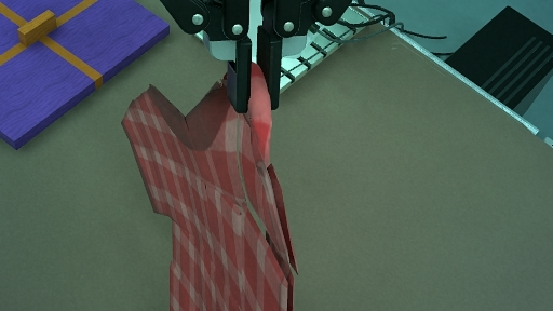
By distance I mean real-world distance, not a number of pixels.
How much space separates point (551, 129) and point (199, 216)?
5.973 feet

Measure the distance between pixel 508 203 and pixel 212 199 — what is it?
24.63 inches

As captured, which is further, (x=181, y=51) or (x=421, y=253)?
(x=181, y=51)

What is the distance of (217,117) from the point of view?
15.89 inches

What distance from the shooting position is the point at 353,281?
33.94 inches

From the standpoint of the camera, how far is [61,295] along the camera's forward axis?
793 millimetres

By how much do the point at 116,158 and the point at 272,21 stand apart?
2.065ft

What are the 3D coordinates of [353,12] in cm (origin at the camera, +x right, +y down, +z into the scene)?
(12.2, -22.7, 110.2)

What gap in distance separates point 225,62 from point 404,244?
1.240ft

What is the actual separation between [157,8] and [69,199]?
0.364 meters

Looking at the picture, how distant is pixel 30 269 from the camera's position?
80.5cm

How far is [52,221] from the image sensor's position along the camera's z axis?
0.844 meters

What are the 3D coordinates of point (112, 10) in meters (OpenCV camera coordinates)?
(-0.244, -0.217, 1.035)

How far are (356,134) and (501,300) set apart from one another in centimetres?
29.8

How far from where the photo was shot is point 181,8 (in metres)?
0.297

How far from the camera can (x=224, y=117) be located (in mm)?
398

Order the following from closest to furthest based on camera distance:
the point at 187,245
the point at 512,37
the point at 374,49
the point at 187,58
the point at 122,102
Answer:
the point at 187,245, the point at 122,102, the point at 187,58, the point at 374,49, the point at 512,37

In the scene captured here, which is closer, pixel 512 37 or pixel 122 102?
pixel 122 102

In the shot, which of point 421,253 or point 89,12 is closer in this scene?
point 421,253

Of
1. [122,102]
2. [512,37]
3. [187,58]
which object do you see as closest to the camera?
[122,102]

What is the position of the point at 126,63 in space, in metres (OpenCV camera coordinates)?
(-0.215, -0.133, 0.997)

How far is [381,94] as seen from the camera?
105.1 centimetres

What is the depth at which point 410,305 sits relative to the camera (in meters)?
0.856
